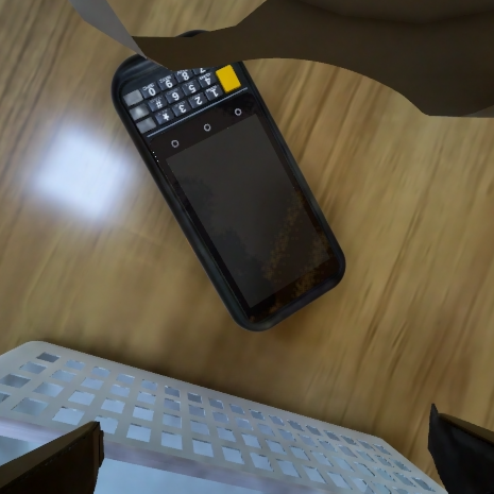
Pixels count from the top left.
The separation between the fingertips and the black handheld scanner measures 10.3 cm.
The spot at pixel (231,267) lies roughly 8.3 cm from the fingertips.
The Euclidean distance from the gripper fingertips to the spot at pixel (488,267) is 22.9 cm.
